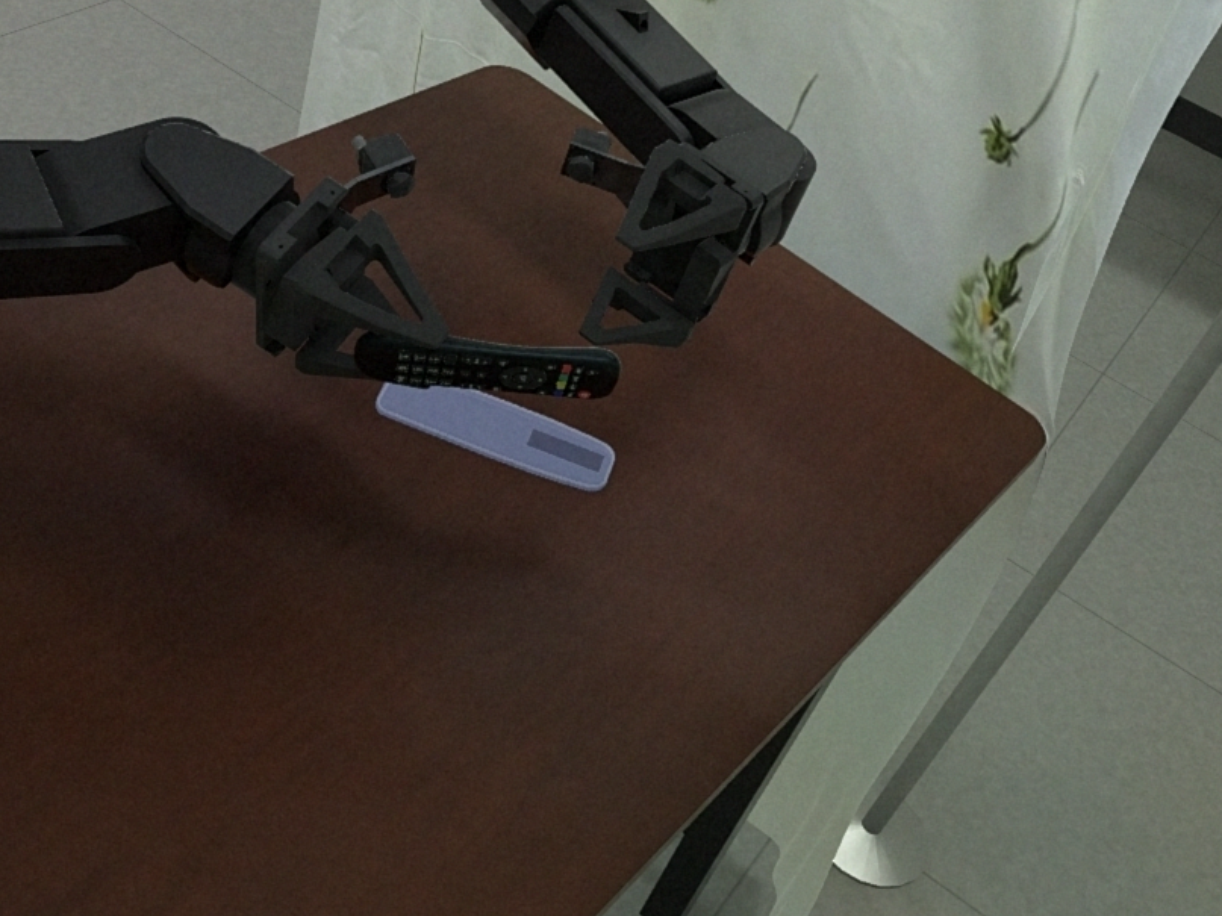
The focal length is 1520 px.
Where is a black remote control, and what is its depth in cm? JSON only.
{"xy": [450, 364], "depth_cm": 82.7}
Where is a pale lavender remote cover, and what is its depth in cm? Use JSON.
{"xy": [503, 426], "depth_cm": 102.0}
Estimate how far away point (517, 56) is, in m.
1.474
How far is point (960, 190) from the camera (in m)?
1.197
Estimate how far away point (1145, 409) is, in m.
2.602
